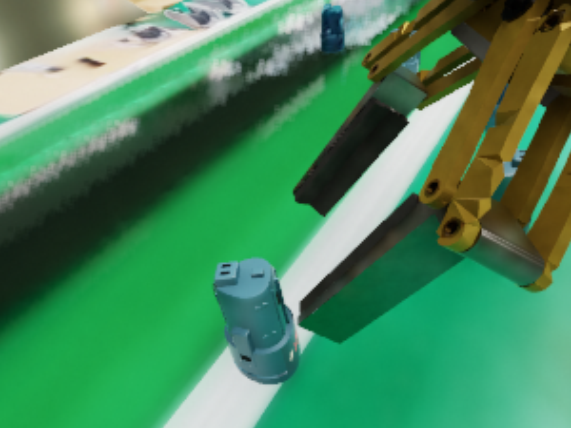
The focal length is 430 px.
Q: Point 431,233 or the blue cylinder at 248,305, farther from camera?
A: The blue cylinder at 248,305
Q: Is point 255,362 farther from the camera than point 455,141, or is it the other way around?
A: Point 255,362
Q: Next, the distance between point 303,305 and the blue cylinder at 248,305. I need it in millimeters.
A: 59 mm
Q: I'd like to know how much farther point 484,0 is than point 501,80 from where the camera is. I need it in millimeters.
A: 27 mm
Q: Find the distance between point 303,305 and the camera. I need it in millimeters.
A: 179 mm
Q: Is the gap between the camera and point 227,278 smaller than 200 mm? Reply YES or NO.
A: NO
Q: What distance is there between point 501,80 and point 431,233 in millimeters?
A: 47 mm
